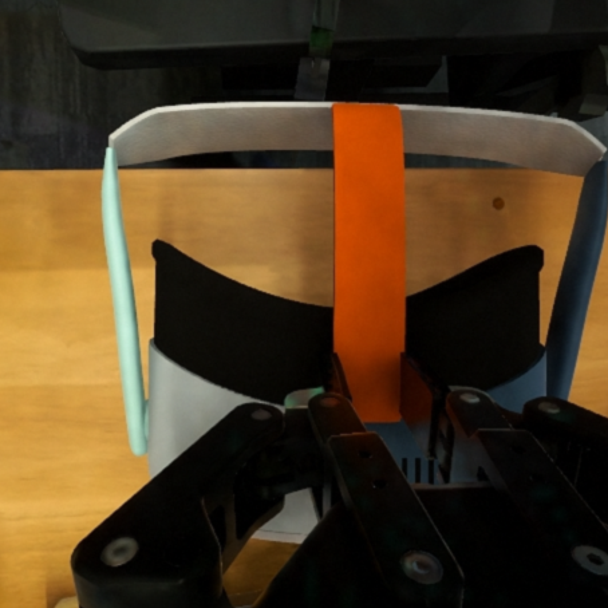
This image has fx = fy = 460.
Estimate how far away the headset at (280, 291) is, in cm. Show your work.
Actual size: about 19.0 cm
Edge pixels: (111, 288), (590, 297)
Apparent size = sqrt((590 - 111)^2 + (297 - 288)^2) = 479 px
Distance = focal length * actual size / apparent size = 460 * 19.0 / 479 = 18.2 cm
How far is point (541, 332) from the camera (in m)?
0.330
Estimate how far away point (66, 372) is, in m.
0.308
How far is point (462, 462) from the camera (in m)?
0.109
